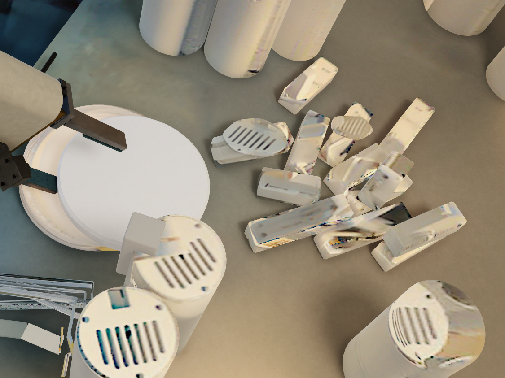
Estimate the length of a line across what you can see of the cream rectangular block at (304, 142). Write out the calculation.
True size: about 3.5 cm
Edge pixels: (295, 139), (320, 148)
Size in the image = sqrt((320 - 295)^2 + (148 - 139)^2) = 27 px
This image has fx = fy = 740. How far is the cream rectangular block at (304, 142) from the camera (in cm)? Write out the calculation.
Depth = focal length * true size / size in the image = 740 * 3.5 / 27 = 95.9 cm
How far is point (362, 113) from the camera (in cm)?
95.2
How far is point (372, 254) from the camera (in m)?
0.88
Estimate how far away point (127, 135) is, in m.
0.84
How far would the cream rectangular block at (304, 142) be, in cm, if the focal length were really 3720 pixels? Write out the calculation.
Depth = focal length * true size / size in the image = 3720 * 3.5 / 27 = 482.2 cm
